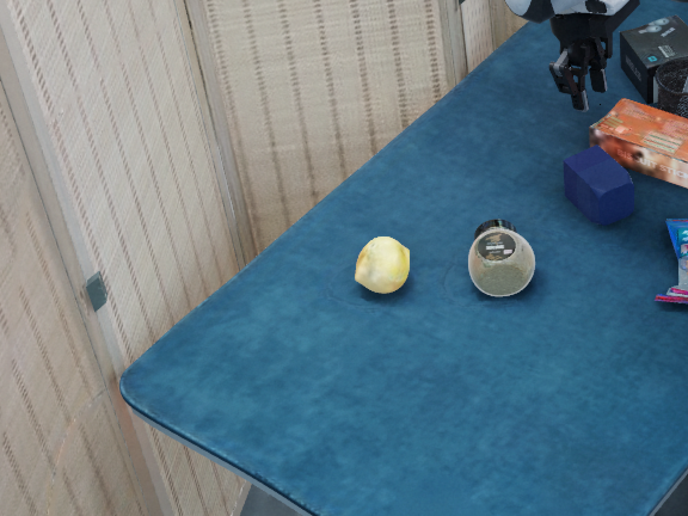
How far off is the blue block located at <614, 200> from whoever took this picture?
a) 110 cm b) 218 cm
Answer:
b)
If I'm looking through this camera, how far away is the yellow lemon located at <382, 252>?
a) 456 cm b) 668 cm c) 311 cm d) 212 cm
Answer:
d)
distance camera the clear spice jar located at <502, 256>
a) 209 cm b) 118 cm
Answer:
a)
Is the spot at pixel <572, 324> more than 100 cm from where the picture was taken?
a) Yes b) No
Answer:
a)
